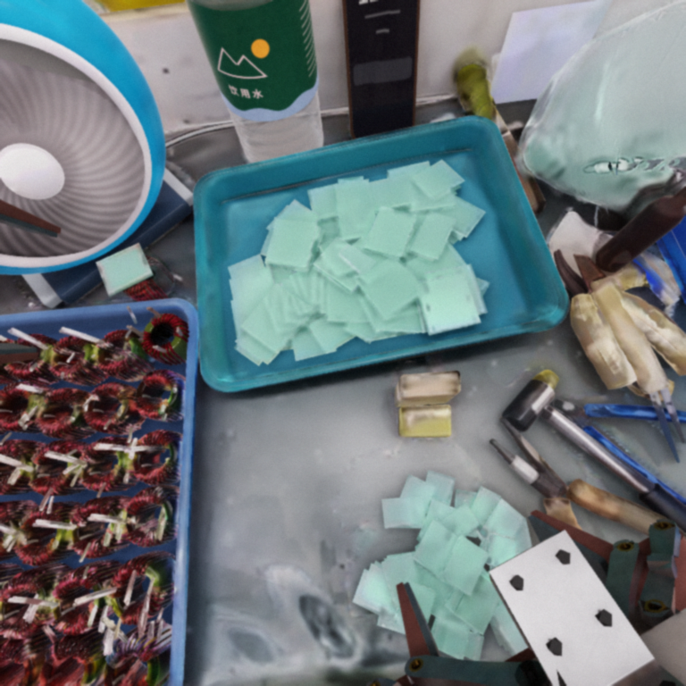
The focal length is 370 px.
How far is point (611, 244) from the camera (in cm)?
34.9
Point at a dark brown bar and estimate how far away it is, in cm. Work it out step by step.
Position in the image: (645, 222)
Opposite edges: (634, 217), (654, 242)
Size in the image = √((654 − 634)² + (242 − 217)²) = 32 px
Actual size ≈ 2.8 cm
Depth = focal length × actual size / size in the image = 370 × 2.8 / 32 = 32.4 cm
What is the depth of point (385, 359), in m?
0.324
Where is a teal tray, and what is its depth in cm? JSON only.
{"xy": [228, 211], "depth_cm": 42.9}
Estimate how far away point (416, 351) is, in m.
0.323
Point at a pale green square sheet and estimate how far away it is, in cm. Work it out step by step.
Position in the image: (439, 305)
Opposite edges: (421, 310), (472, 297)
Size in the image = √((472 − 421)² + (310 − 297)²) = 53 px
Actual size ≈ 4.9 cm
Depth = focal length × actual size / size in the image = 370 × 4.9 / 53 = 34.2 cm
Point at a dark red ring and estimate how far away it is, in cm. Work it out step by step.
Position in the image: (100, 410)
Opposite edges: (88, 399), (144, 419)
Size in the image = √((144 − 88)² + (419 − 399)²) = 59 px
Actual size ≈ 5.4 cm
Depth = focal length × actual size / size in the image = 370 × 5.4 / 59 = 33.9 cm
